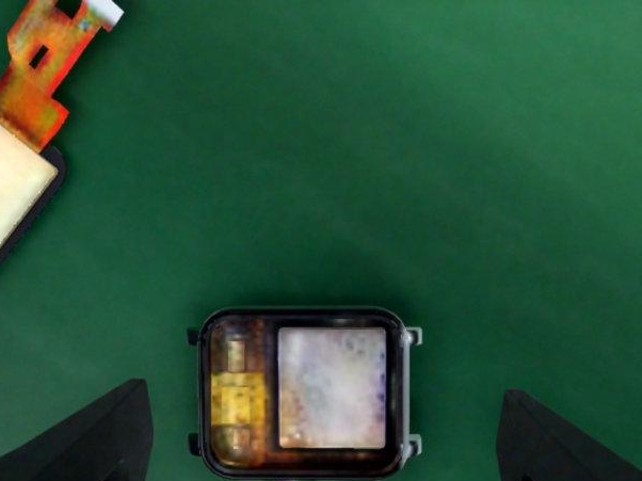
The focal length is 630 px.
From fingertips to the surface at (78, 12), what's the distance?

Approx. 3.9 inches

From fingertips to the surface at (47, 176), what's the distance?

Approx. 3.2 inches

From fingertips to the black housing located at (257, 373), what's the distance?

Approx. 1.1 inches

From fingertips to the surface at (390, 374), what's the distance?

Approx. 1.1 inches

